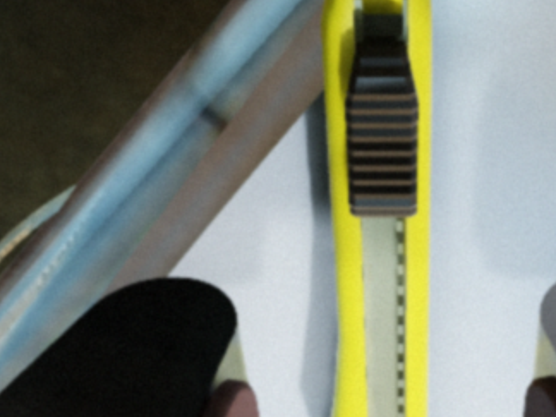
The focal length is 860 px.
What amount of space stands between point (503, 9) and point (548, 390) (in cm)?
5.6

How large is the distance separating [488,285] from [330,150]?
4.4 centimetres

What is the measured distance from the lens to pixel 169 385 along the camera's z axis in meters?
0.103

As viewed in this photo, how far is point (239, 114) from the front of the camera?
0.192m

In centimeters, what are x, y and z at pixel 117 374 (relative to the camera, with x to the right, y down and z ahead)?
(-1.9, 2.0, 10.5)

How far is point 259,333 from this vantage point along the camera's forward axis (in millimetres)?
164

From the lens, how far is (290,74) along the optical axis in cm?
16.5

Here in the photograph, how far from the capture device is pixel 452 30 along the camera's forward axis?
0.126 meters

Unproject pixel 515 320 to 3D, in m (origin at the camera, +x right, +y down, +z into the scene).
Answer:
(0.044, 0.021, 0.156)

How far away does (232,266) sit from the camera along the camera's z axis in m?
0.155

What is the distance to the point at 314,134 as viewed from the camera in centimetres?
13.8

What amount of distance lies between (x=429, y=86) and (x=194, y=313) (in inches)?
1.80

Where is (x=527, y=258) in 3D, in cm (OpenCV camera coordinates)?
(4.4, 0.9, 14.8)

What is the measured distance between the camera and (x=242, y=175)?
150 millimetres

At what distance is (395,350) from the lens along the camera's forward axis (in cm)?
15.3
